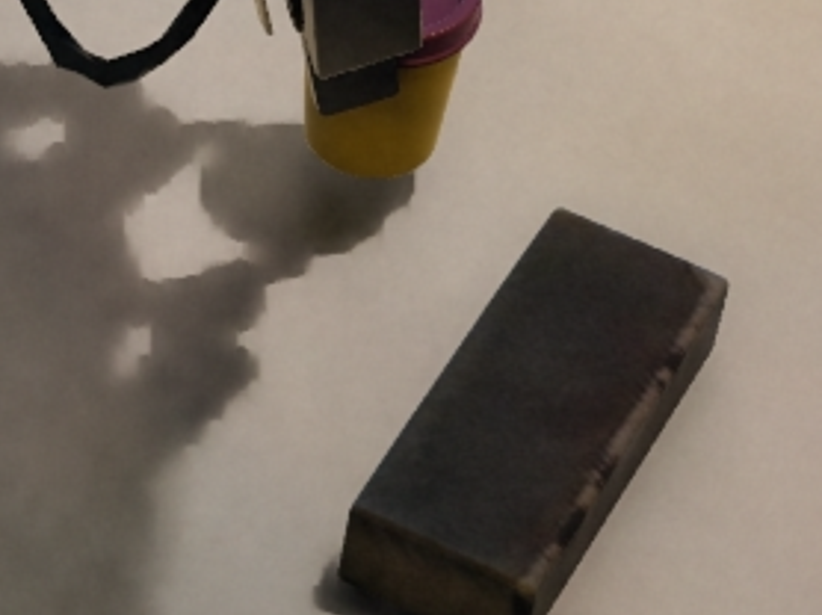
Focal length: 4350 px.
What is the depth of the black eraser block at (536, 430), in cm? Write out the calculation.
Physical size ~ 5.4 cm
Opposite edges: (443, 372), (626, 486)
Apparent size = sqrt((626 - 443)**2 + (486 - 372)**2) = 216 px
Distance from the camera = focal length * physical size / apparent size = 4350 * 5.4 / 216 = 108.8 cm
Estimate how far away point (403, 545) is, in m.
1.05
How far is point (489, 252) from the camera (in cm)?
115.8
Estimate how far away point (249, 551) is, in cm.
107.8
